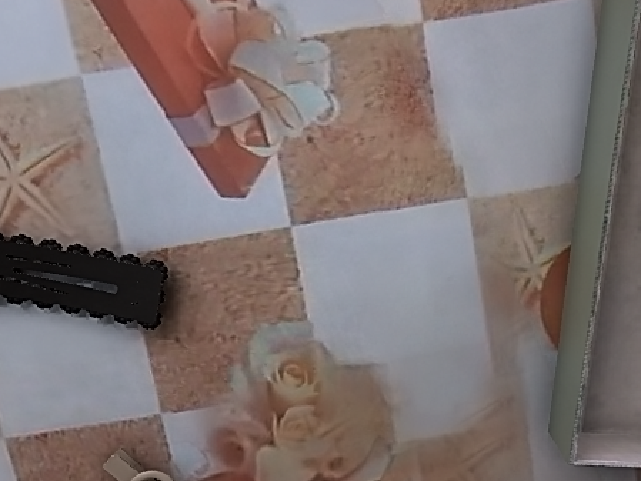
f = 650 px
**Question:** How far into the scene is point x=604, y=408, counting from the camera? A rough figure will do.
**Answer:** Estimated at 0.25m.

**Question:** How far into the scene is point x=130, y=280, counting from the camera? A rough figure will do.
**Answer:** Estimated at 0.25m.

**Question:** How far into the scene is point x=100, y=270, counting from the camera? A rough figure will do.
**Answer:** Estimated at 0.26m.

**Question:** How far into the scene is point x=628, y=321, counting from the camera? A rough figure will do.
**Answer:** Estimated at 0.25m.

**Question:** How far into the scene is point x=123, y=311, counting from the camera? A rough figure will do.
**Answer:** Estimated at 0.26m.

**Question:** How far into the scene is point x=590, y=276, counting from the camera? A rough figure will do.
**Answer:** Estimated at 0.23m.

